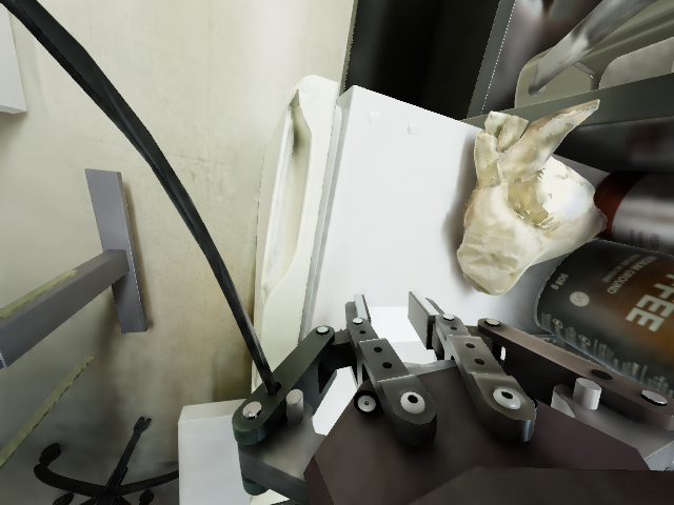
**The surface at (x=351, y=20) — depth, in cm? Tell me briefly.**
Approximately 83.8 centimeters.

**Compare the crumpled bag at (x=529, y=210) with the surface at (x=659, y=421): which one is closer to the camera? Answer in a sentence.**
That's the surface at (x=659, y=421).

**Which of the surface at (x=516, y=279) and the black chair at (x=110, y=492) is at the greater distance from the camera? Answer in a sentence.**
The black chair at (x=110, y=492) is further.

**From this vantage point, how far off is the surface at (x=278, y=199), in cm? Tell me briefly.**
21.2 centimeters.

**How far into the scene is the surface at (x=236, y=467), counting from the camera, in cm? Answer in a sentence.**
The camera is 46.4 centimeters from the surface at (x=236, y=467).

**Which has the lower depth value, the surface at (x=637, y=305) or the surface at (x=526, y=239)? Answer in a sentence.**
The surface at (x=526, y=239) is nearer the lens.

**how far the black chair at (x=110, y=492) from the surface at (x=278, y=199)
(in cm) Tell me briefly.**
Straight line: 174.0 centimeters.

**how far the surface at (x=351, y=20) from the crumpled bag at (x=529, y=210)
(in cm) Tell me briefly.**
103.4 centimeters or so.

